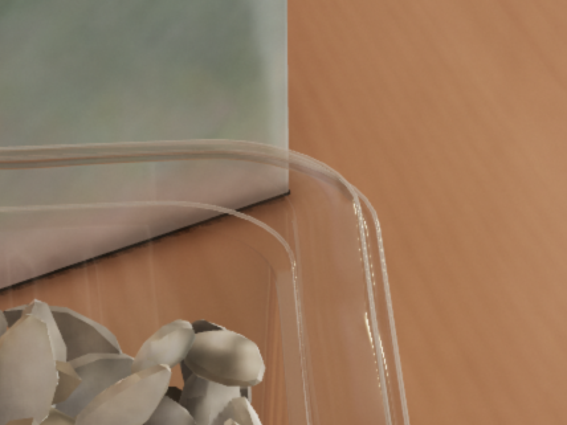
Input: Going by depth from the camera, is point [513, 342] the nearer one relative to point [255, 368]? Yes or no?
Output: no
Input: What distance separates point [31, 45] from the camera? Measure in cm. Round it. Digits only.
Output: 58
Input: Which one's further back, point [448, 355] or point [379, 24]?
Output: point [379, 24]
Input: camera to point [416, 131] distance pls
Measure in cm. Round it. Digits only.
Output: 65
